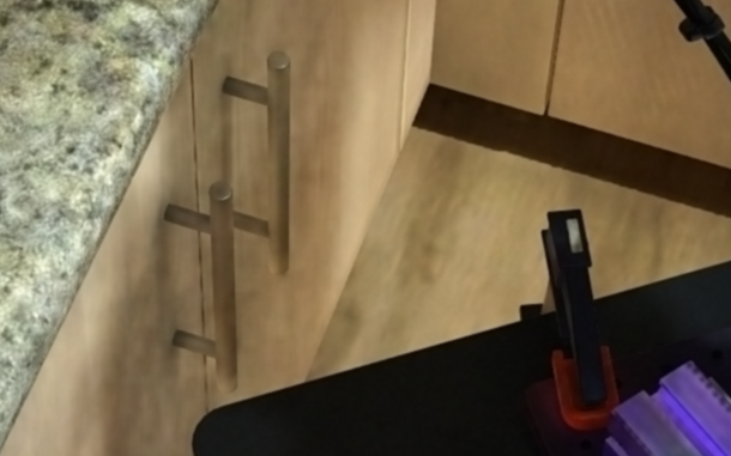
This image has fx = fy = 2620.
How far does the camera sit from the surface at x=423, y=248? A rough figure will do. Tell me briefly.
Around 7ft.

How far back from the lens is the surface at x=16, y=256? A rough figure will do. Tell me briefly.
Approximately 4ft.

How long would a straight line from the surface at x=16, y=256 to the surface at x=392, y=244 be? A rough figure will do. Tell me briefly.
Just about 3ft.

I'd like the distance from the camera to the surface at x=318, y=6. A rough figure will do. Tell me briefly.
5ft, roughly.

What distance separates the surface at x=392, y=244 from the camera? A rough figure will do. Tell me briefly.
It's roughly 7ft from the lens.

What's the distance from my viewpoint to the surface at x=524, y=138? A rough figure will do. Tell me briefly.
That's 7ft.

